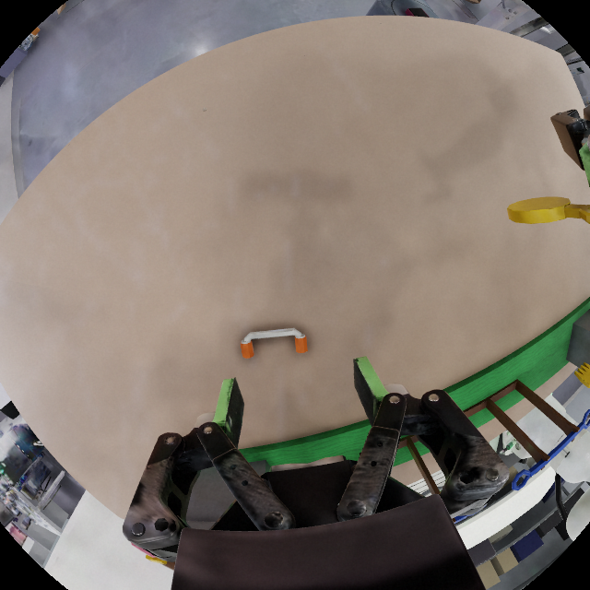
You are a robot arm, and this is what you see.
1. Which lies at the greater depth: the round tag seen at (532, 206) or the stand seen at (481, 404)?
the stand
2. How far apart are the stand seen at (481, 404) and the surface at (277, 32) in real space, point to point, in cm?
about 45.7cm
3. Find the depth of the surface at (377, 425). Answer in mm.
about 93mm
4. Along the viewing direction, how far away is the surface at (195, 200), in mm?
about 183mm
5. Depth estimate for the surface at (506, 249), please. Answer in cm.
about 20.5cm
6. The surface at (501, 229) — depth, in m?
about 0.199m
